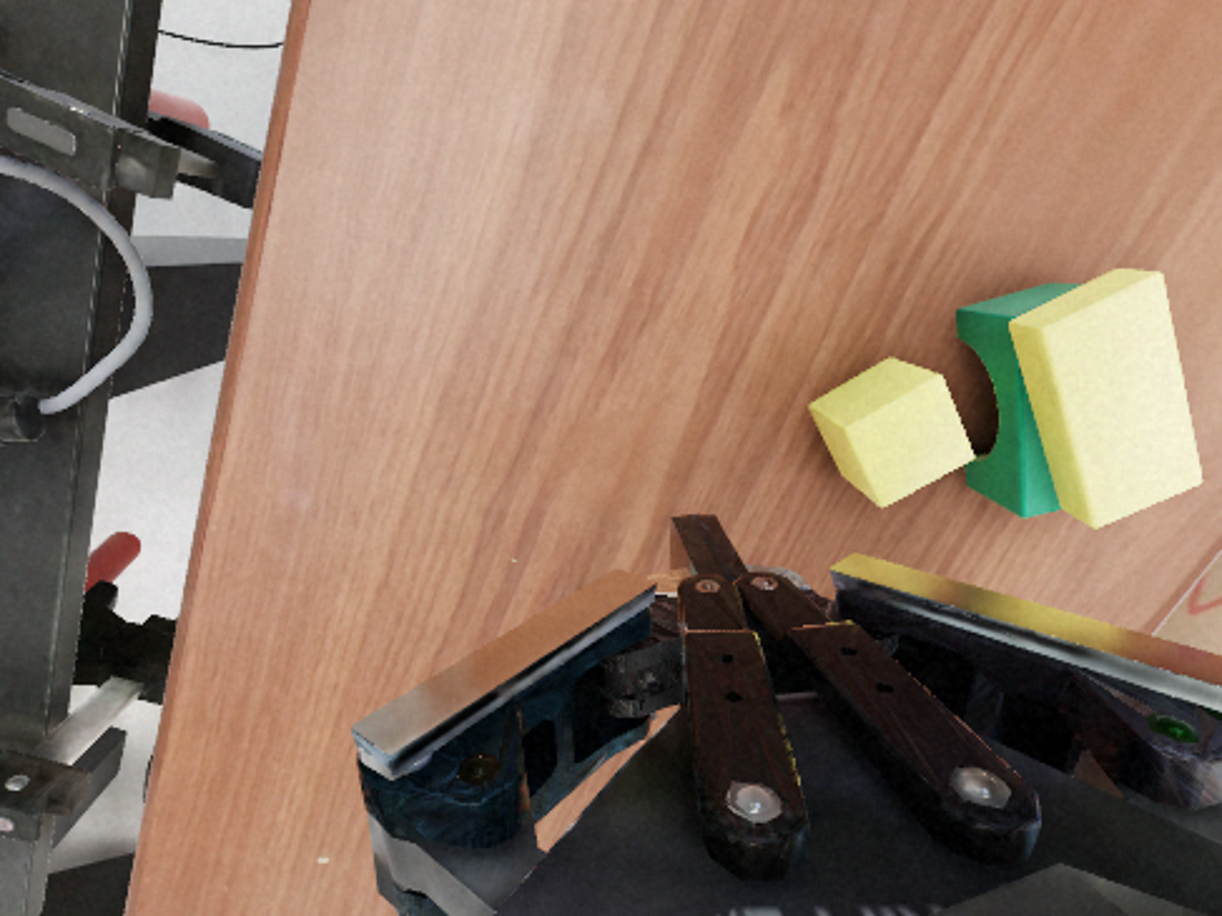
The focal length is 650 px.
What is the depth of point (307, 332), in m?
0.20
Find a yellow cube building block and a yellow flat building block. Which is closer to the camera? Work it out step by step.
Yellow cube building block: at (894, 430), depth ≈ 18.0 cm
Yellow flat building block: at (1085, 335), depth ≈ 15.6 cm
Comparison: 15.6 < 18.0
Closer to the camera: yellow flat building block
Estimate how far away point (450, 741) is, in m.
0.09
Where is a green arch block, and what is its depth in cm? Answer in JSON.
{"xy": [1012, 465], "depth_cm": 18.8}
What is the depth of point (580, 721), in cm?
12.2
